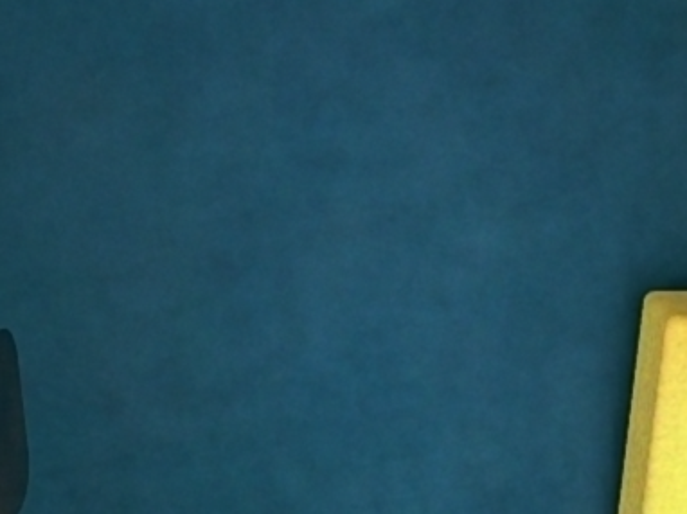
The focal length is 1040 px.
Need depth of pixel <531, 184> from the camera. [mm]
Roughly 235 mm from the viewpoint.
Need depth of pixel <53, 65> from the camera. [mm]
Roughly 226 mm from the viewpoint.
Need depth of pixel <150, 227> from the camera. [mm]
Roughly 236 mm from the viewpoint.
Need depth of pixel <121, 389> from the camera. [mm]
Roughly 248 mm from the viewpoint.
Need depth of pixel <80, 295> from the camera. [mm]
Roughly 241 mm from the viewpoint.
